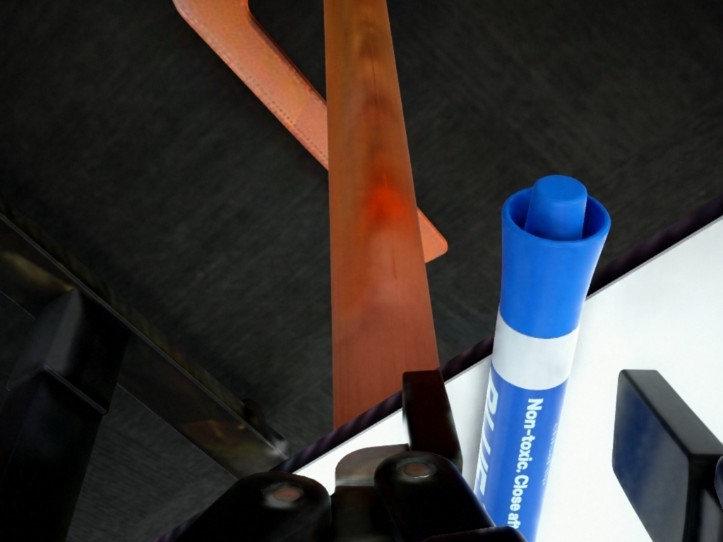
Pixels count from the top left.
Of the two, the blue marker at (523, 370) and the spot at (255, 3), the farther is the spot at (255, 3).
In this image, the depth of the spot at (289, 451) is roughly 1042mm.
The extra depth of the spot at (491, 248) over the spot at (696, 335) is 769mm.
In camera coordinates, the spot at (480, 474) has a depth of 196mm.
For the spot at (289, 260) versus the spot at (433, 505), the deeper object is the spot at (289, 260).
